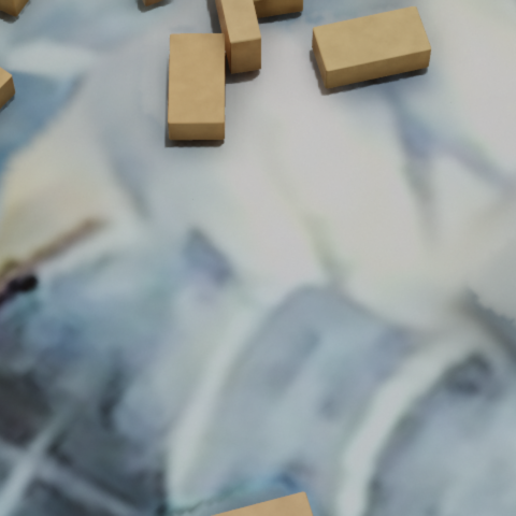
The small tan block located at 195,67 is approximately 1.0 centimeters in width.
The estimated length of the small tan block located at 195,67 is 2.0 centimeters.
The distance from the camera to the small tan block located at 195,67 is 32.2 centimeters.
